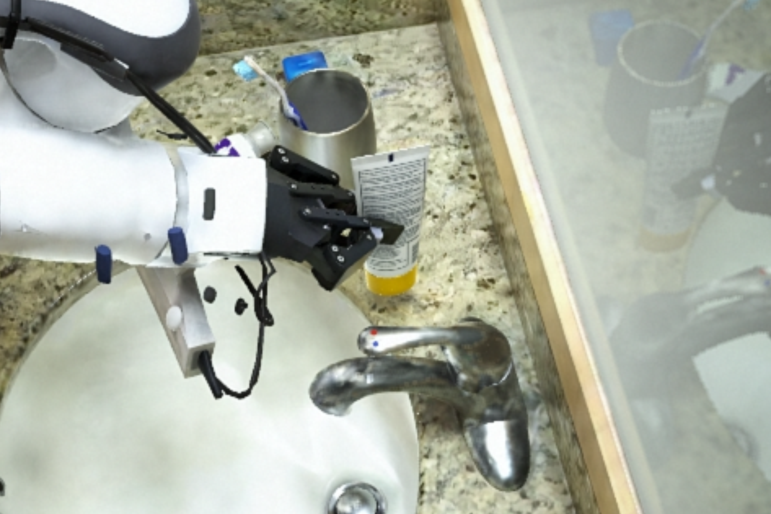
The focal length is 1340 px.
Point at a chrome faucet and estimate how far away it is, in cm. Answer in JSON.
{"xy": [489, 348], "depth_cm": 100.8}
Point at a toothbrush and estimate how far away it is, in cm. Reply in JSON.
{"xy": [248, 69], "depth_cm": 108.6}
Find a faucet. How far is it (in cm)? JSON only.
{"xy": [493, 452], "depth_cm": 104.9}
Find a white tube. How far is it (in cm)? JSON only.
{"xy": [388, 190], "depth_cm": 102.7}
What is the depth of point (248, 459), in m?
1.228
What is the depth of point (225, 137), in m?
1.226
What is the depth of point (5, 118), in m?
0.861
